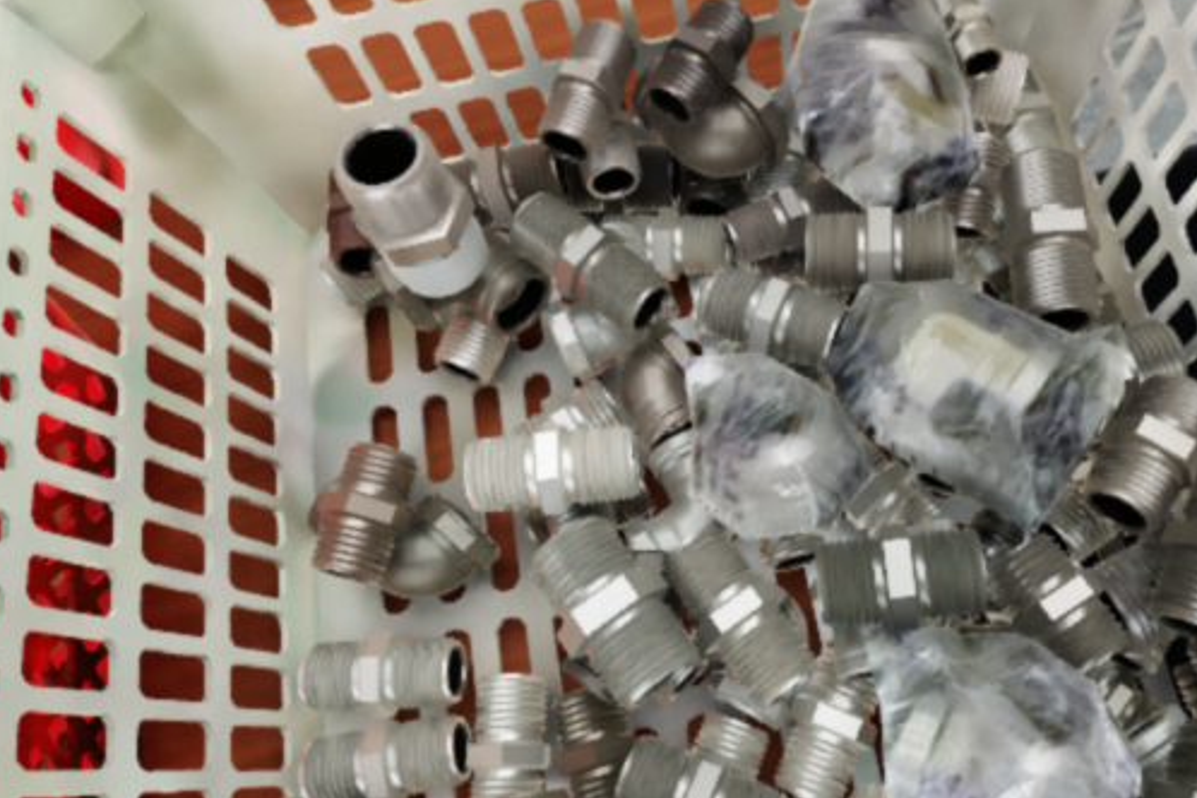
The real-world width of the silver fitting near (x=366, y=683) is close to 23 millimeters.
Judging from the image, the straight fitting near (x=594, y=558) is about 45 millimeters long.
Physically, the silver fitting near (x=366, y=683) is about 45 millimeters in length.
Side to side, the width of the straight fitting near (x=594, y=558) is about 28 millimeters.
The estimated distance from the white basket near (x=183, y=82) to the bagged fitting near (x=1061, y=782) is 302 millimeters.
